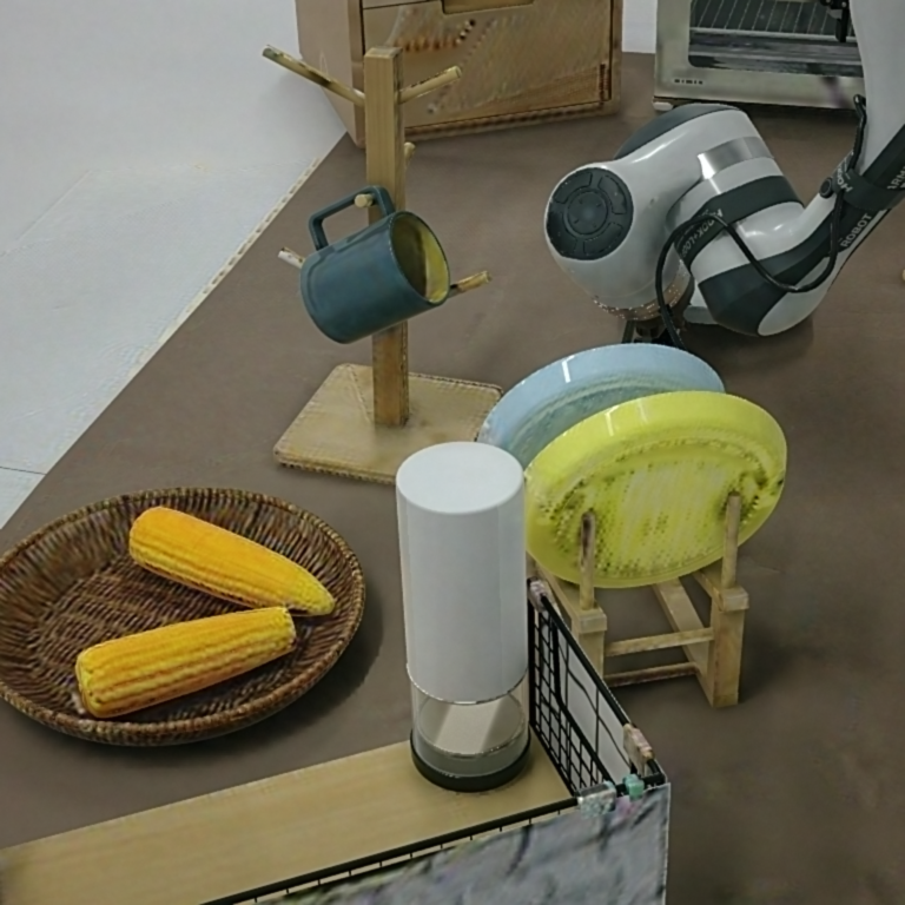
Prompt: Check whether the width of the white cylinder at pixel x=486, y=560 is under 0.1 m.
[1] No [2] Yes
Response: [2]

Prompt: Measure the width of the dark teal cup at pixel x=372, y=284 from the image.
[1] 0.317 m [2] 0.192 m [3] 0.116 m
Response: [3]

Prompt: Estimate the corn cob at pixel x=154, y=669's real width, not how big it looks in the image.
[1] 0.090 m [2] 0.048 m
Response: [2]

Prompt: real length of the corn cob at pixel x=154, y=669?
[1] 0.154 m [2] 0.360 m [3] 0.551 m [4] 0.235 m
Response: [1]

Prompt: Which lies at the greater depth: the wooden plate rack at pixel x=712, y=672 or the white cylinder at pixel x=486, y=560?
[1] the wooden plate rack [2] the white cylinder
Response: [1]

